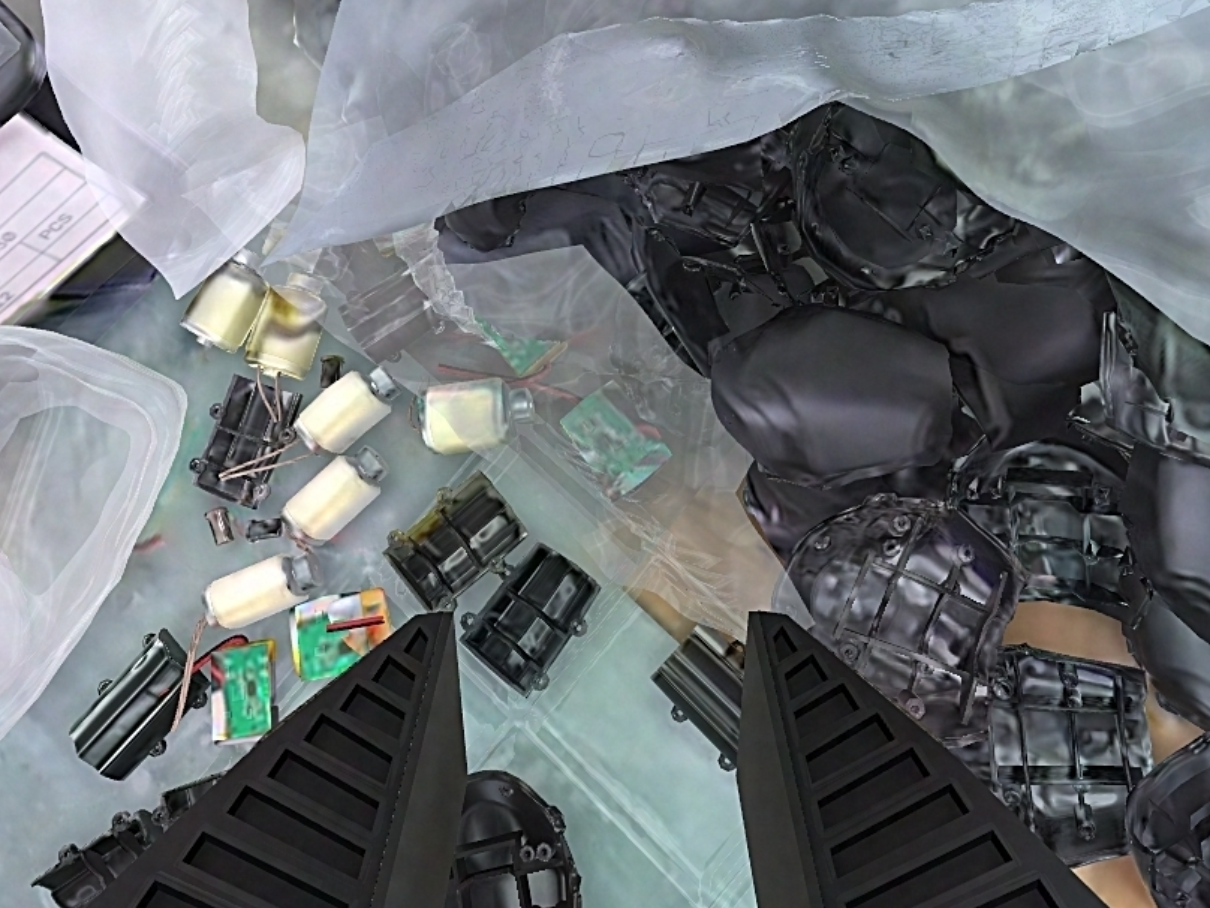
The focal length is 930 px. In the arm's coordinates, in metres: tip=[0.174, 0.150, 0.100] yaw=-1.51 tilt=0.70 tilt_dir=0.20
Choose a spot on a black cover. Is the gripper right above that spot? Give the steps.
Black cover: pixel (120, 706)
Going straight down, the gripper lands at: (676, 626)
Gap right in the image ≈ -0.169 m
Gap up in the image ≈ -0.024 m
Image right, in the arm's axes = (cos(yaw), sin(yaw)) = (cos(-1.51), sin(-1.51)) = (0.061, -0.998)
Image up, in the arm's axes = (-sin(yaw), cos(yaw)) = (0.998, 0.061)
Move = gap right × image right + gap up × image up = -0.169 × (0.061, -0.998) + (-0.024) × (0.998, 0.061) = (-0.034, 0.167) m
New position = tip + move = (0.174, 0.150) + (-0.034, 0.167) = (0.140, 0.317) m
Length of the move = √((-0.034)² + 0.167²) = 0.170 m
Lined up (within 0.02 m)? 0.170 ≥ 0.02, so no
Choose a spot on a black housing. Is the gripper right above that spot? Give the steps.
Black housing: pixel (852, 402)
Going straight down, the gripper lands at: (676, 626)
Gap right in the image ≈ 0.049 m
Gap up in the image ≈ 0.056 m
Image right, in the arm's axes = (cos(yaw), sin(yaw)) = (cos(-1.51), sin(-1.51)) = (0.061, -0.998)
Image up, in the arm's axes = (-sin(yaw), cos(yaw)) = (0.998, 0.061)
Move = gap right × image right + gap up × image up = 0.049 × (0.061, -0.998) + 0.056 × (0.998, 0.061) = (0.059, -0.045) m
New position = tip + move = (0.174, 0.150) + (0.059, -0.045) = (0.233, 0.105) m
Length of the move = √(0.059² + (-0.045)²) = 0.074 m
Lined up (within 0.02 m)? 0.074 ≥ 0.02, so no
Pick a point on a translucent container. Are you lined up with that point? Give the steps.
Translucent container: pixel (9, 573)
Going straight down, the gripper lands at: (676, 626)
Gap right in the image ≈ -0.205 m
Gap up in the image ≈ 0.015 m
Image right, in the arm's axes = (cos(yaw), sin(yaw)) = (cos(-1.51), sin(-1.51)) = (0.061, -0.998)
Image up, in the arm's axes = (-sin(yaw), cos(yaw)) = (0.998, 0.061)
Move = gap right × image right + gap up × image up = -0.205 × (0.061, -0.998) + 0.015 × (0.998, 0.061) = (0.002, 0.206) m
New position = tip + move = (0.174, 0.150) + (0.002, 0.206) = (0.176, 0.356) m
Length of the move = √(0.002² + 0.206²) = 0.206 m
Lined up (within 0.02 m)? 0.206 ≥ 0.02, so no
